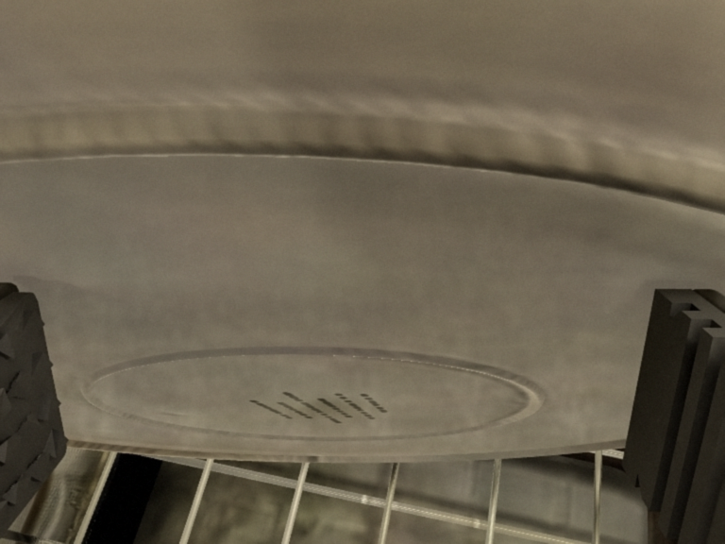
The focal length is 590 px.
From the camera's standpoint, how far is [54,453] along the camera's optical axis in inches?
2.76

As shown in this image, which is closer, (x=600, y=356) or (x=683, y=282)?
(x=683, y=282)

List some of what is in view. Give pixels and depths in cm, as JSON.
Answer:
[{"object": "wire dish rack", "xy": [493, 526], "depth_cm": 27.0}]

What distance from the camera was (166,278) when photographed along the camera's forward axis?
0.231 ft

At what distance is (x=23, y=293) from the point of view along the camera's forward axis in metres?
0.066

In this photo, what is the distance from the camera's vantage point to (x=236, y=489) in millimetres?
328

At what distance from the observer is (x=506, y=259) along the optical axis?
0.065 meters

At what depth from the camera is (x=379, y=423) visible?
16.9 cm

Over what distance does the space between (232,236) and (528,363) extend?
2.59 inches

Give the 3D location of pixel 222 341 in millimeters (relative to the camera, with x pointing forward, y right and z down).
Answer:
(95, -23, 11)

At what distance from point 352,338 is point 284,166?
48 mm

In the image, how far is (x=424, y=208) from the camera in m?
0.055

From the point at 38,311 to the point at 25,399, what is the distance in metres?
0.010

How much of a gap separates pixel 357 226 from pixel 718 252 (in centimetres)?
3.9

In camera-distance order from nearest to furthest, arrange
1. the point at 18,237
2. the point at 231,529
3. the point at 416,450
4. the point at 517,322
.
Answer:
1. the point at 18,237
2. the point at 517,322
3. the point at 416,450
4. the point at 231,529

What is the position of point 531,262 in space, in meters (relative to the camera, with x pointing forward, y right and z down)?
(0.065, 0.019, -0.001)

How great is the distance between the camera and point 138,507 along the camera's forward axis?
0.320 m

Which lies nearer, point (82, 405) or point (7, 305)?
point (7, 305)
